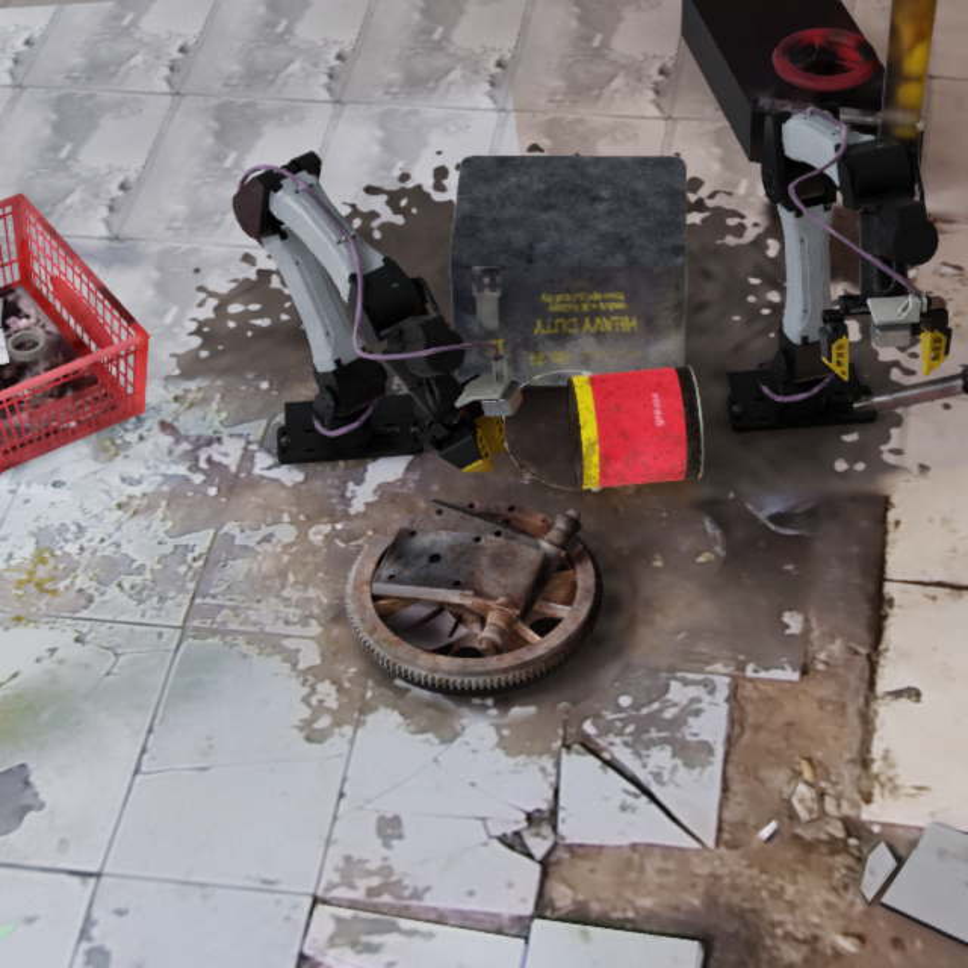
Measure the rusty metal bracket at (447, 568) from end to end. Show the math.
Real size ≈ 19.9 cm
Edges: (385, 555), (532, 586)
Apparent size = √((532 - 385)² + (586 - 555)²) = 150 px
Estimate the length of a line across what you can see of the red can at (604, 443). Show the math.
Real size ≈ 14.8 cm
Edges: (601, 373), (606, 486)
Apparent size = √((606 - 601)² + (486 - 373)²) = 113 px
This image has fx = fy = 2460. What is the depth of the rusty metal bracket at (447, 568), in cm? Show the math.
Depth = focal length × real size / apparent size = 2460 × 19.9 / 150 = 326.4 cm
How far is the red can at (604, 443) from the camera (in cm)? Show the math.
Depth = focal length × real size / apparent size = 2460 × 14.8 / 113 = 322.2 cm
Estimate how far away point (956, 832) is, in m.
2.82
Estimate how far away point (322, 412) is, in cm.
330.2
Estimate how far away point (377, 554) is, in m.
3.14
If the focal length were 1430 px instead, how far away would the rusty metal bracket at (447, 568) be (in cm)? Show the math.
Depth = focal length × real size / apparent size = 1430 × 19.9 / 150 = 189.7 cm
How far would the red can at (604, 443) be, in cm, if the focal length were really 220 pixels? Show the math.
Depth = focal length × real size / apparent size = 220 × 14.8 / 113 = 28.8 cm
